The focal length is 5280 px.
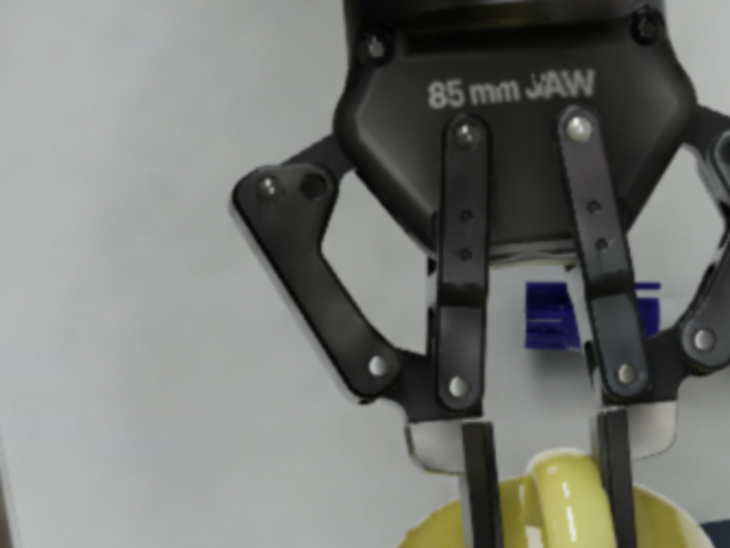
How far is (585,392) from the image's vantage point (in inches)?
57.88

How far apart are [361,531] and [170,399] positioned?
0.074 metres

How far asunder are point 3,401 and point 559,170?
301mm

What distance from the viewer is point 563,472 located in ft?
3.978

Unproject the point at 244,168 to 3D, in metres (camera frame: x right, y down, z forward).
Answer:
(-0.035, -0.031, 1.538)

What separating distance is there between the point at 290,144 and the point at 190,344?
0.088 m

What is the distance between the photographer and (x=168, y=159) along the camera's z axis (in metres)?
1.540

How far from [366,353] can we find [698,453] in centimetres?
26.5

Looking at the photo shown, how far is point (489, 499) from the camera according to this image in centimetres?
120.9

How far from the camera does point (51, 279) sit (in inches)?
59.21

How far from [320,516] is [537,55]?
0.254 meters

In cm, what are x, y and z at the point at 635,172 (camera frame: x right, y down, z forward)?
(6.2, -2.3, 121.6)

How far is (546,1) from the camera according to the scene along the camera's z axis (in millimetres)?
1192

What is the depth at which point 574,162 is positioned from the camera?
47.56 inches

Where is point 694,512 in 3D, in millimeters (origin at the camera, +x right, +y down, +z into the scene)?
(90, 65, 1437)

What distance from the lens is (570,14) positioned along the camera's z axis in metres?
1.198

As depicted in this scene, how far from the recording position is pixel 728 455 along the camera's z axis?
1.452 metres
